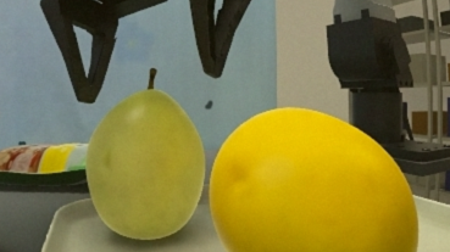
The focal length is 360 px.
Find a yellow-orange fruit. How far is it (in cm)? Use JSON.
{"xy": [325, 190], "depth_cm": 9.5}
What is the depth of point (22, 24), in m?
0.529
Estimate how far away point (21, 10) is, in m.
0.526
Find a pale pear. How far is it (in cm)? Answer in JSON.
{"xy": [139, 185], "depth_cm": 17.0}
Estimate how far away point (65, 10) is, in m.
0.212
